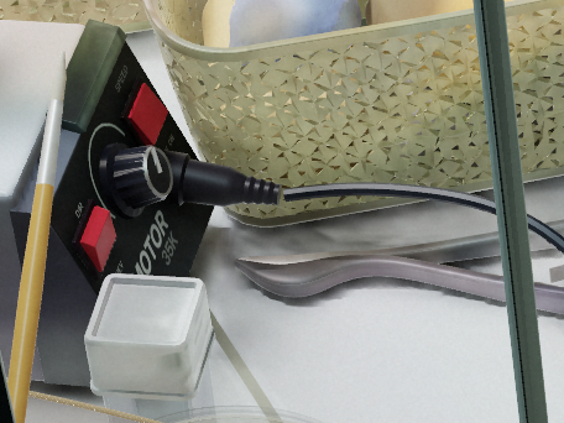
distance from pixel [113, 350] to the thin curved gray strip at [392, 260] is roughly 0.13m
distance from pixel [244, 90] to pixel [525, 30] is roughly 0.09m
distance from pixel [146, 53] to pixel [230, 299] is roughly 0.14m
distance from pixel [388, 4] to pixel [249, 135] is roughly 0.07m
